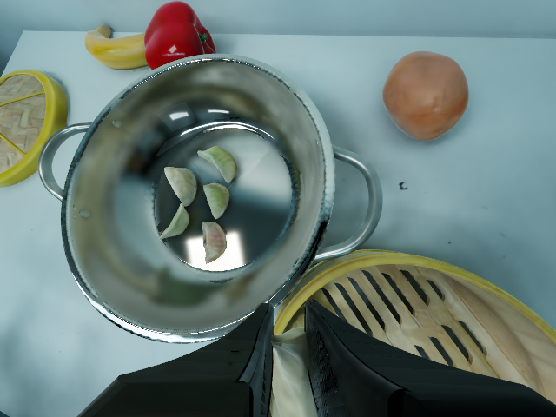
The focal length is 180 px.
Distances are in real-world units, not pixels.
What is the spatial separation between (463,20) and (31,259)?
66.3cm

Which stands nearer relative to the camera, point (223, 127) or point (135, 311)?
point (135, 311)

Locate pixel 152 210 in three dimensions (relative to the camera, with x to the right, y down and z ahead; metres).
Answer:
(-0.174, 0.003, 0.250)

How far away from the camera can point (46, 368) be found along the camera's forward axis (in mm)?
237

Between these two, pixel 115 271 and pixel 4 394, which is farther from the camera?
pixel 4 394

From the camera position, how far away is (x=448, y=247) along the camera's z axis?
7.41 inches

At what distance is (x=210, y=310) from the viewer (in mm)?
175

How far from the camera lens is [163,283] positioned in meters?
0.207

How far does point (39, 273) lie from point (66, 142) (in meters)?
0.210

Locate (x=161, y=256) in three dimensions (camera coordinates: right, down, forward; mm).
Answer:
(-149, 62, 231)

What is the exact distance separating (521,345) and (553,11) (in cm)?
33.4

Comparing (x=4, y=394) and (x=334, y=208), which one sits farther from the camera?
(x=4, y=394)

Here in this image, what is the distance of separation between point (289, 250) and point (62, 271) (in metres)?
0.333

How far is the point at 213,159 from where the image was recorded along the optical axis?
215mm

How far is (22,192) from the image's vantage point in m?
0.298

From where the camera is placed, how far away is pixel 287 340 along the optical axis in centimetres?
6.9

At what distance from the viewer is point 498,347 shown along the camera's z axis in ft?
0.481
